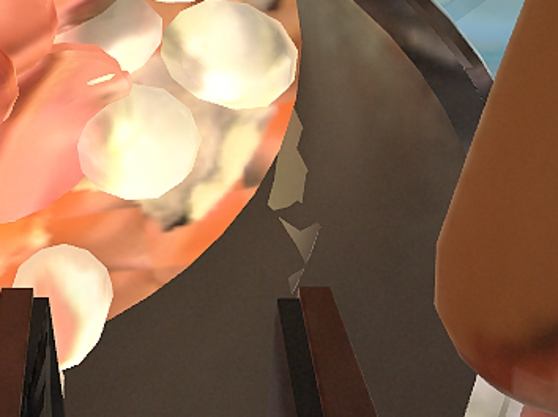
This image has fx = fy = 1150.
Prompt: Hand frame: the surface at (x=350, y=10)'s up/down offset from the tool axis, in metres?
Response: 0.042 m up

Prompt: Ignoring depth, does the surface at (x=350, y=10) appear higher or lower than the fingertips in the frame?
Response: higher

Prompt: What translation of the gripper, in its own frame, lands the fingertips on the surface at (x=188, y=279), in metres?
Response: 0.008 m to the right, 0.043 m down, 0.075 m forward

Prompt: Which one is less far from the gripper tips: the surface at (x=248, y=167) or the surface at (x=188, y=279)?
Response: the surface at (x=248, y=167)

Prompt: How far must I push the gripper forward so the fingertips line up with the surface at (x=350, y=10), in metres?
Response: about 0.025 m

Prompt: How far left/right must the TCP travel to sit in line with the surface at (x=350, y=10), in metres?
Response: 0.026 m to the right

